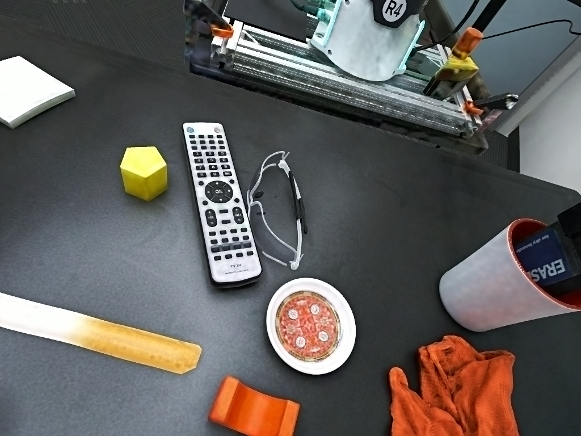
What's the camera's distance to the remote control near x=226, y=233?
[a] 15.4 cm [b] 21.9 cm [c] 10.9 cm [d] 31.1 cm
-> d
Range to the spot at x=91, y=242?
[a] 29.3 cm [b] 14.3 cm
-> a
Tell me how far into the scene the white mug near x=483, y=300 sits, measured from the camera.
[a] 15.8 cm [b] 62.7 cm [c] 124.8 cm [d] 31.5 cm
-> d
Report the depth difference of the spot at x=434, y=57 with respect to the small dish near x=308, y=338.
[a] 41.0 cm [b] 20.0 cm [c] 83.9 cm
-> a
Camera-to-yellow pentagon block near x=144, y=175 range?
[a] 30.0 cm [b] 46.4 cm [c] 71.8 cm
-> a
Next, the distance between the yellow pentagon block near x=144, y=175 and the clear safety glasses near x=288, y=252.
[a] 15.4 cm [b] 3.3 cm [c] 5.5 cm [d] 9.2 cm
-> a
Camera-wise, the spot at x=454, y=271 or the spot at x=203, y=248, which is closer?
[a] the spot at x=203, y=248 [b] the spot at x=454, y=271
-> a
